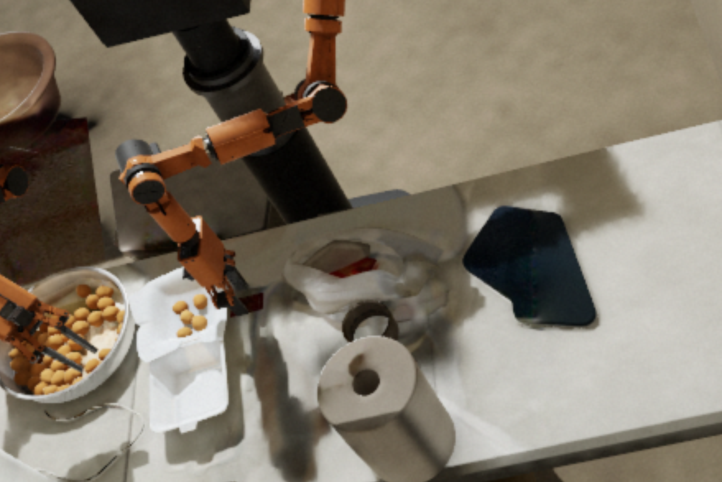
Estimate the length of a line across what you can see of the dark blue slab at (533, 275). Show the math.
Actual size ~ 14.9 cm
Opposite edges: (510, 299), (570, 239)
Size in pixels = sqrt((570 - 510)**2 + (299 - 239)**2) = 85 px
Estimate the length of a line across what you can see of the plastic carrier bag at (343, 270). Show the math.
Actual size ~ 28.1 cm
Opposite edges: (288, 283), (442, 249)
Size in pixels = sqrt((442 - 288)**2 + (283 - 249)**2) = 158 px
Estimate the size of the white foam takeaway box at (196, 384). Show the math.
Actual size ~ 12.8 cm
Opposite edges: (149, 384), (226, 384)
Size in pixels = 226 - 149 = 77 px
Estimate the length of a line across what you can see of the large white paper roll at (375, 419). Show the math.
Actual size ~ 13.9 cm
Opposite edges: (345, 440), (428, 384)
Size in pixels = sqrt((428 - 345)**2 + (440 - 384)**2) = 100 px
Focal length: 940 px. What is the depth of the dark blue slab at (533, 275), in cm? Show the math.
Depth = focal length * actual size / size in pixels = 940 * 14.9 / 85 = 164.8 cm
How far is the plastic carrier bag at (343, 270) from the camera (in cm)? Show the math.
Depth = focal length * actual size / size in pixels = 940 * 28.1 / 158 = 167.2 cm
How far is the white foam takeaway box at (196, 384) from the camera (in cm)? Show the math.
Depth = focal length * actual size / size in pixels = 940 * 12.8 / 77 = 156.3 cm
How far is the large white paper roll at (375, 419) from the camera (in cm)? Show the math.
Depth = focal length * actual size / size in pixels = 940 * 13.9 / 100 = 130.7 cm
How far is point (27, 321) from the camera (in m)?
1.464
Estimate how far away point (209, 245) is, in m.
1.536
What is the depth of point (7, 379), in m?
1.695
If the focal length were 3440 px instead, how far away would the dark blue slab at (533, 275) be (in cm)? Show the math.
Depth = focal length * actual size / size in pixels = 3440 * 14.9 / 85 = 603.0 cm
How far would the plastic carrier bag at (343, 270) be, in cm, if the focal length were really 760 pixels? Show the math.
Depth = focal length * actual size / size in pixels = 760 * 28.1 / 158 = 135.2 cm
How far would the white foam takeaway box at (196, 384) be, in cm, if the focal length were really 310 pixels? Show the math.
Depth = focal length * actual size / size in pixels = 310 * 12.8 / 77 = 51.5 cm
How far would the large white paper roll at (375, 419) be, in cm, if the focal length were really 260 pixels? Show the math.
Depth = focal length * actual size / size in pixels = 260 * 13.9 / 100 = 36.1 cm
